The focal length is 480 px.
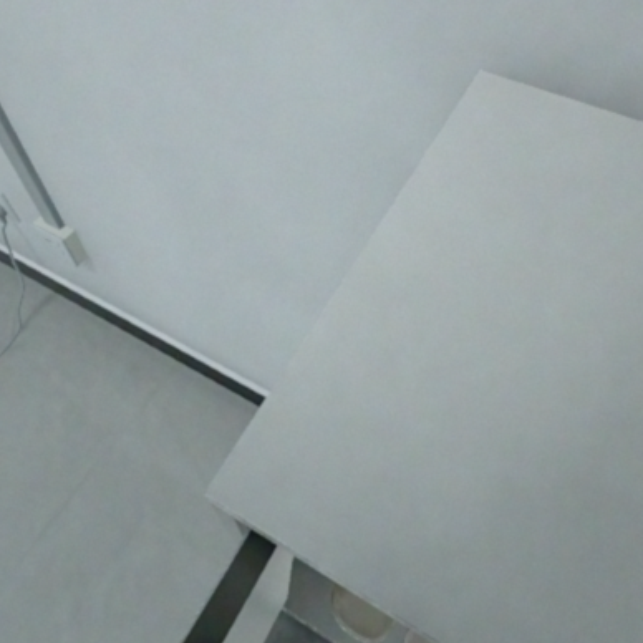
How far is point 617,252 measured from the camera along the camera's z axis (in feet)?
0.78

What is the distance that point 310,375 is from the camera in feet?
0.63

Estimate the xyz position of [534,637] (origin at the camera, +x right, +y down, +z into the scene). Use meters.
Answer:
(0.065, 0.095, 0.152)

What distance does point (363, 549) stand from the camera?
161 millimetres

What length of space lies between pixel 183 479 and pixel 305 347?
0.93 metres

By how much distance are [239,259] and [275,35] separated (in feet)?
1.12

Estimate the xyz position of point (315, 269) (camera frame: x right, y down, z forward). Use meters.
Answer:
(-0.009, -0.071, 0.614)

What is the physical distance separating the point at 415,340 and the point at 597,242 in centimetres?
11.7

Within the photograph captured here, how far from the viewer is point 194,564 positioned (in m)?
0.94

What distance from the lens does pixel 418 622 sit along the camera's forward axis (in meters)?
0.15

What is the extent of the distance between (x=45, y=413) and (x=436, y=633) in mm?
1139

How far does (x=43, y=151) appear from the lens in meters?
0.73

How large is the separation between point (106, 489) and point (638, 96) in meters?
1.07

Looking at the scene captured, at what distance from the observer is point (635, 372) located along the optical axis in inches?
8.01

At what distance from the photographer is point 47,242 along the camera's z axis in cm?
92.1

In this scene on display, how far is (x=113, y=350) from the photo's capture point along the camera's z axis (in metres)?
1.17

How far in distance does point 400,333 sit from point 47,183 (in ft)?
2.71

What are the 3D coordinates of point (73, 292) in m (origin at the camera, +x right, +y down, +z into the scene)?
(-0.613, -0.078, 1.162)
